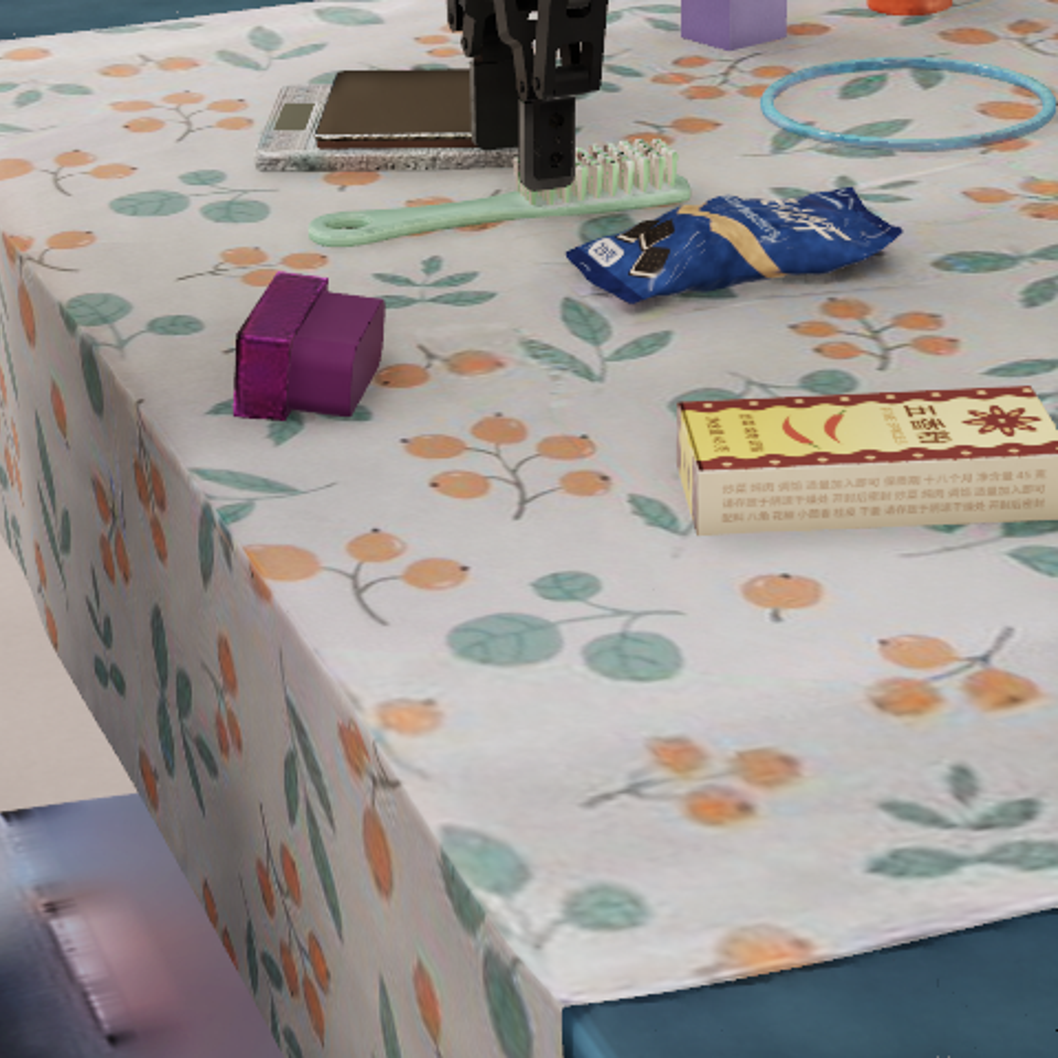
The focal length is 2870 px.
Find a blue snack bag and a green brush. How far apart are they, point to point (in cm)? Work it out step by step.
Blue snack bag: at (666, 250), depth ≈ 109.9 cm
Green brush: at (633, 181), depth ≈ 120.8 cm
Gap in the image plane ≈ 3.9 cm
Depth gap = 120.8 - 109.9 = 10.9 cm
Total distance = sqrt(gap in the image plane^2 + depth gap^2) = sqrt(3.9^2 + 10.9^2) = 11.6 cm
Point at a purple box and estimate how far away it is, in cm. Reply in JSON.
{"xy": [336, 344], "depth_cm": 100.2}
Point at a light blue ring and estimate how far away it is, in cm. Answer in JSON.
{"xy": [979, 67], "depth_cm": 134.3}
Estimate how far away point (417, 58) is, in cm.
141.9
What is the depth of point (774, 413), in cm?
94.3
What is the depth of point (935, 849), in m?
0.741
